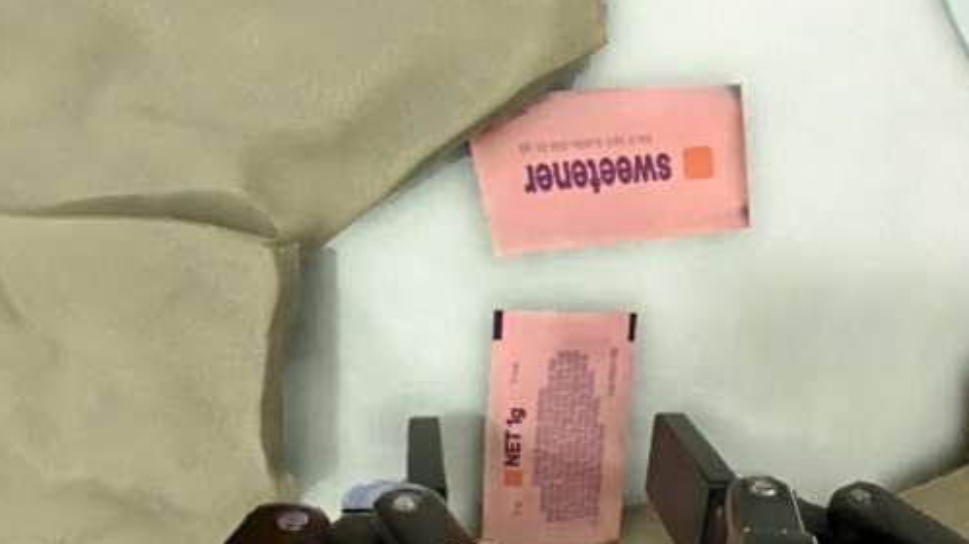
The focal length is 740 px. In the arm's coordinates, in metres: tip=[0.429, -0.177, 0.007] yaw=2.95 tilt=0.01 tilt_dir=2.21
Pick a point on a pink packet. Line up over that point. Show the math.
Pink packet: at (569, 426)
Spot straight below the gripper: (541, 439)
Gap right in the image ≈ 0.006 m
Gap up in the image ≈ 0.003 m
Image right, in the arm's axes = (cos(yaw), sin(yaw)) = (cos(2.95), sin(2.95)) = (-0.982, 0.190)
Image up, in the arm's axes = (-sin(yaw), cos(yaw)) = (-0.190, -0.982)
Move = gap right × image right + gap up × image up = 0.006 × (-0.982, 0.190) + 0.003 × (-0.190, -0.982) = (-0.006, -0.002) m
New position = tip + move = (0.429, -0.177) + (-0.006, -0.002) = (0.423, -0.179) m
Length of the move = √((-0.006)² + (-0.002)²) = 0.006 m
Lined up before moving (within 0.02 m)? 0.006 < 0.02, so yes
